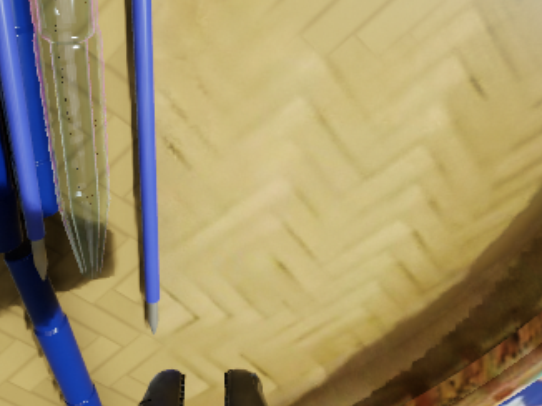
1. Estimate the distance that separates the point at (338, 27) and the blue ink cartridge at (145, 90).
3.5 centimeters
2. What's the straight distance from the point at (311, 235) over to the point at (381, 398)?
4.9 centimeters
3. The blue ink cartridge at (145, 90) — depth?
9.7 centimeters
4. Compute the depth of the point at (115, 173) in camera coordinates.
11.0 centimeters
5. Camera distance of the point at (349, 215)?
12.2 centimeters
